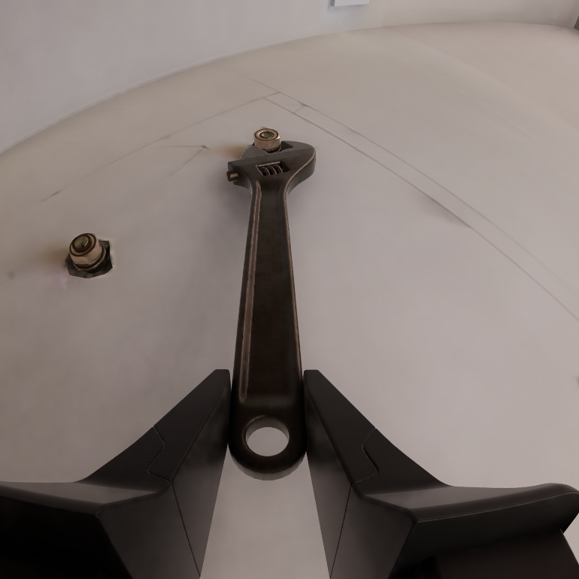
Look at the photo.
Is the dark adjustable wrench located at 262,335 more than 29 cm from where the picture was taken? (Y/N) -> N
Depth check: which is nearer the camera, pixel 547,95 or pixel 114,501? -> pixel 114,501
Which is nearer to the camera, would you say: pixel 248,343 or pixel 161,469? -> pixel 161,469
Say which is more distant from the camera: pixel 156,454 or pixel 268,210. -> pixel 268,210
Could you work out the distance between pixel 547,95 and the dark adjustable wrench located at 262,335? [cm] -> ~55.7 cm
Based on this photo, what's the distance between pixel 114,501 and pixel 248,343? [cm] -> ~8.1 cm
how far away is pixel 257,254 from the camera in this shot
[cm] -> ~15.4 cm
